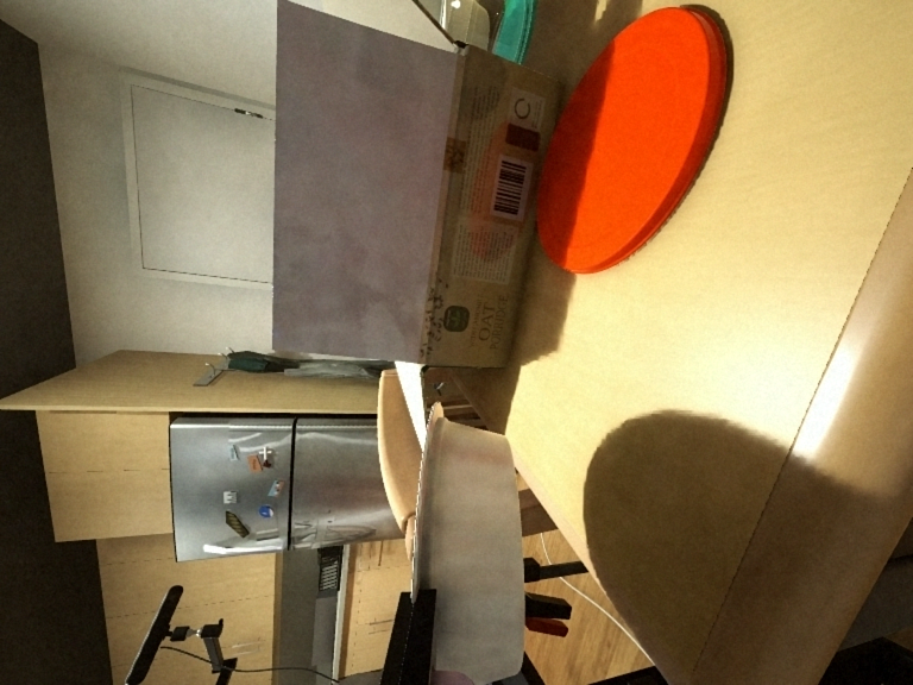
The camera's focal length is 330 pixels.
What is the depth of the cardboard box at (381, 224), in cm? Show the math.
Real span: about 23.1 cm
Edges: (273, 222), (533, 227)
Span in the image = sqrt((533 - 273)^2 + (227 - 222)^2) = 260 px
Distance = focal length * real span / span in the image = 330 * 23.1 / 260 = 29.3 cm
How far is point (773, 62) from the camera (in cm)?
14.3
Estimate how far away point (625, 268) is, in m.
0.213
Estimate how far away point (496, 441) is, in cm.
16.4
